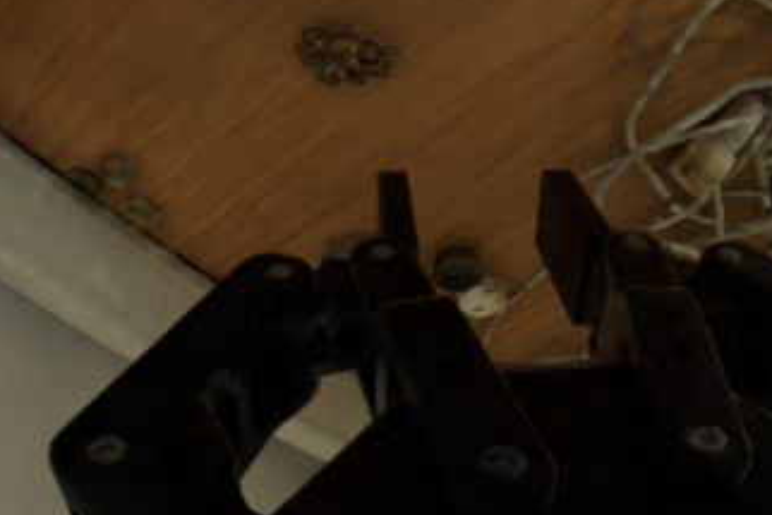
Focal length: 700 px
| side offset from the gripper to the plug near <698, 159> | right by 12cm |
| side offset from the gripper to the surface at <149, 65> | left by 11cm |
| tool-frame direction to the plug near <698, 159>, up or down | down |
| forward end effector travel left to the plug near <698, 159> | 11cm |
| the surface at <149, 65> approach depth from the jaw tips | 12cm |
